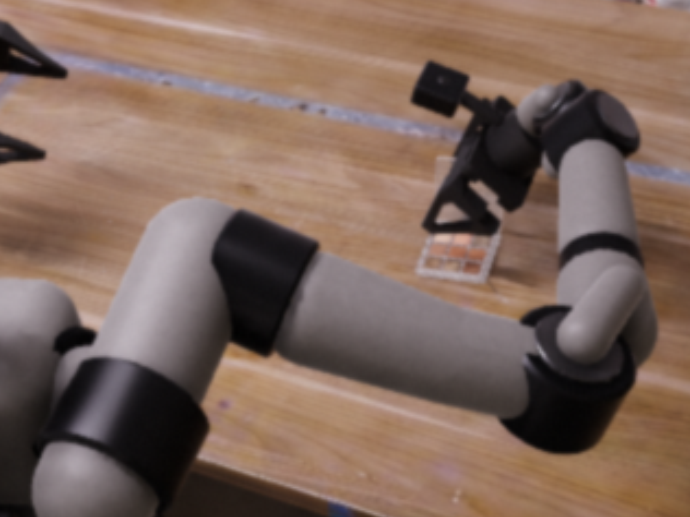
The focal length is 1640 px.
- Pick the nearer of the spot at (99, 411) and the spot at (60, 121).
- the spot at (99, 411)
- Pick the nearer of the spot at (485, 358) and the spot at (267, 439).
- the spot at (485, 358)
- Pick the nearer of the spot at (326, 485) and the spot at (645, 297).
- the spot at (645, 297)
- Camera-to-spot at (88, 411) range (m)?
- ~1.01 meters
- Estimate the distance that separates the spot at (326, 485) and the spot at (267, 439). In m, please.
- ~0.08 meters
- Compute the norm of the vector from the spot at (645, 297) to the spot at (485, 358). In m, please.
- ~0.15 meters
- Please determine how far apart the spot at (60, 121) and the spot at (88, 411) are. In m, please.
- ~0.86 meters
